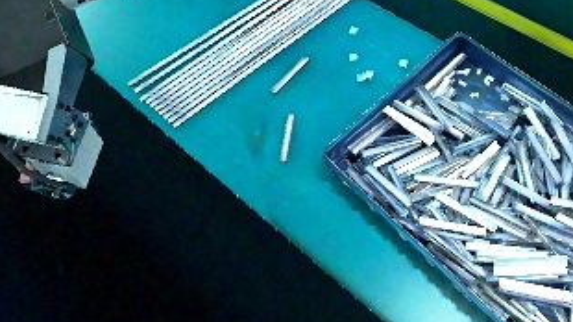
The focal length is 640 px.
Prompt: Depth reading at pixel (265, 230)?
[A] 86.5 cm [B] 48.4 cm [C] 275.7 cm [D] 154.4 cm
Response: [A]

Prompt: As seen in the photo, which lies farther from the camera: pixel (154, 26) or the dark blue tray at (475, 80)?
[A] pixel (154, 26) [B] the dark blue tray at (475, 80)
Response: [A]

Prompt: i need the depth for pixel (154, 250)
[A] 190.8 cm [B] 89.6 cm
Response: [B]

